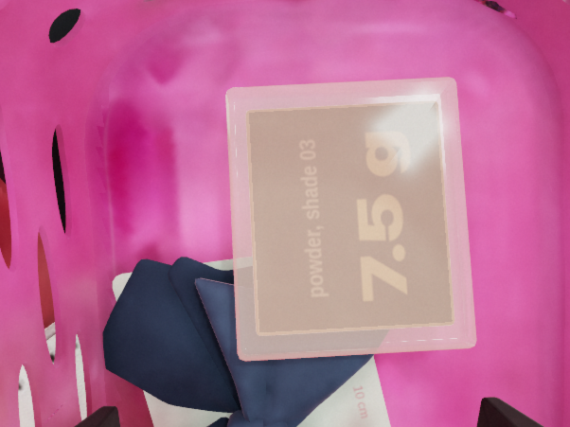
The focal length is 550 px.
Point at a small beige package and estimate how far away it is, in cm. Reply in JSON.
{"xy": [334, 210], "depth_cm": 14.4}
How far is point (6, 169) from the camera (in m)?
0.122
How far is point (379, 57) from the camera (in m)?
0.160
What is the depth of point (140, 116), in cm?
16.4
